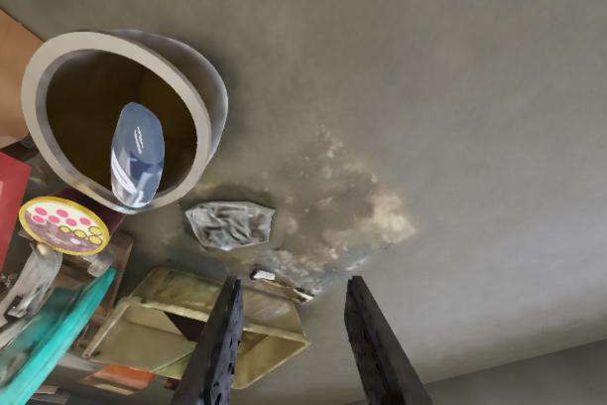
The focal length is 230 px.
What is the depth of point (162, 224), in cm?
72.4
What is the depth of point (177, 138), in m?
0.513
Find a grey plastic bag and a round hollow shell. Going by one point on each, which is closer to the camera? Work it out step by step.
Grey plastic bag: pixel (246, 222), depth ≈ 68.2 cm
Round hollow shell: pixel (89, 96), depth ≈ 39.0 cm
Depths: 39.0 < 68.2
Closer to the camera: round hollow shell
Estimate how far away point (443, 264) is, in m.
0.855
